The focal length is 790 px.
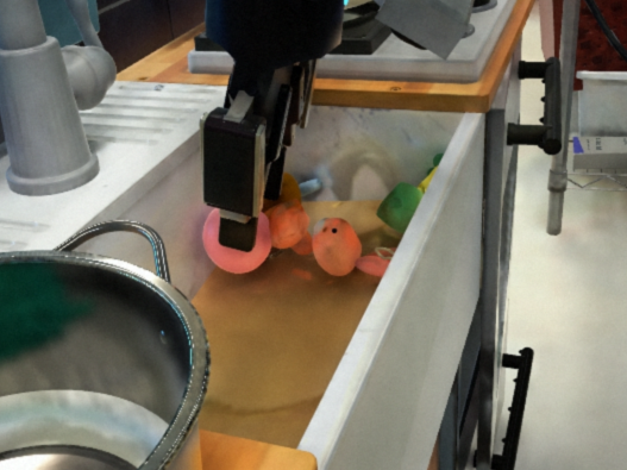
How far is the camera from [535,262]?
1.39m

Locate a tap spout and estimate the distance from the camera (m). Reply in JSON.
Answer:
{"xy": [10, 31], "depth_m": 0.391}

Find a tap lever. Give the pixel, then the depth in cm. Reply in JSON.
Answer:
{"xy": [75, 5], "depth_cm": 43.9}

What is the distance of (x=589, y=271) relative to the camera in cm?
135.2

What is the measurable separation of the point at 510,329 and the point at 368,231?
2.481 feet

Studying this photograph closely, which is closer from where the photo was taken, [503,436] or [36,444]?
[36,444]

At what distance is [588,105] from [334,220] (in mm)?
1112

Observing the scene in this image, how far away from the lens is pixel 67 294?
0.773 ft

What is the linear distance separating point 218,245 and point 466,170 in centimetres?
15.8

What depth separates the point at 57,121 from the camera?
411mm

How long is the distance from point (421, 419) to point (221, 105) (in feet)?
0.80

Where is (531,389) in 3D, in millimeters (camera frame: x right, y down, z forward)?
(301, 214, 1105)

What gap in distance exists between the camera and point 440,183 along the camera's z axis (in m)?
0.43

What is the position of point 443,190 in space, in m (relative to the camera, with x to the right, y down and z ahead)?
(0.068, -0.023, 0.418)

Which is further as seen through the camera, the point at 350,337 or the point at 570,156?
the point at 570,156

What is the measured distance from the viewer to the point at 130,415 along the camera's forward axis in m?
0.25

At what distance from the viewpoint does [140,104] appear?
0.54m

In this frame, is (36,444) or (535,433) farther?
(535,433)

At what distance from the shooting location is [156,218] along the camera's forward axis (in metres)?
0.46
